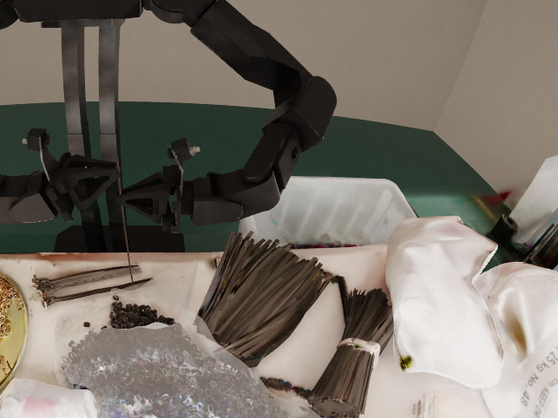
Q: Need to know how much deeper the point at (272, 337) is than the point at (206, 178). A rough figure will do. Don't use digits.
A: Nine centimetres.
Q: Given the large white sack @ (434, 306) and the point at (106, 9), return the one closer to the camera.
A: The point at (106, 9).
Q: Compute the norm of the vector from the point at (13, 285) to the large white sack @ (434, 306). A rough figure will do. Don't use digits.
A: Ninety-two centimetres.
Q: Estimate the distance that separates the point at (272, 337) and the point at (38, 192). A rough figure will do. Don't use digits.
A: Forty-eight centimetres.
Q: What distance separates the point at (38, 192) from the camera? A rough figure will do. Don't use digits.
A: Thirty-eight centimetres.
Q: Report the depth value at the point at (422, 351). A rough figure will do. Don't use digits.
A: Fifty-eight centimetres.
Q: Based on this photo, what's the distance between the point at (106, 9) and the point at (188, 0)? A rough figure will do. Don't use digits.
A: Sixteen centimetres.
